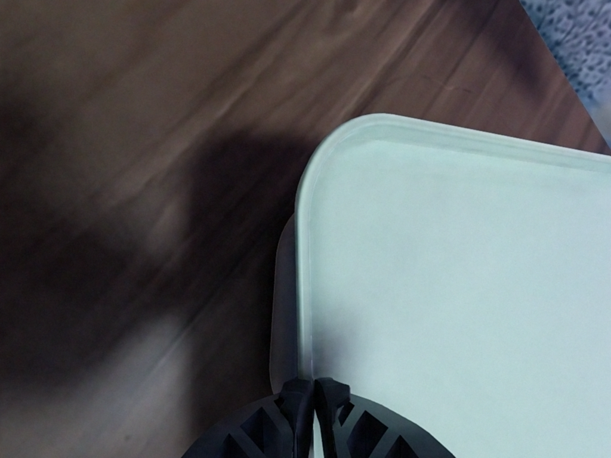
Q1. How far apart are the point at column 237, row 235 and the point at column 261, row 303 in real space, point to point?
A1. Around 0.04 metres, point to point.

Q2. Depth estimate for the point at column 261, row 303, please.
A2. Roughly 0.23 metres from the viewpoint.

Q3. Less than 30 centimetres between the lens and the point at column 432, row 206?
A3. yes

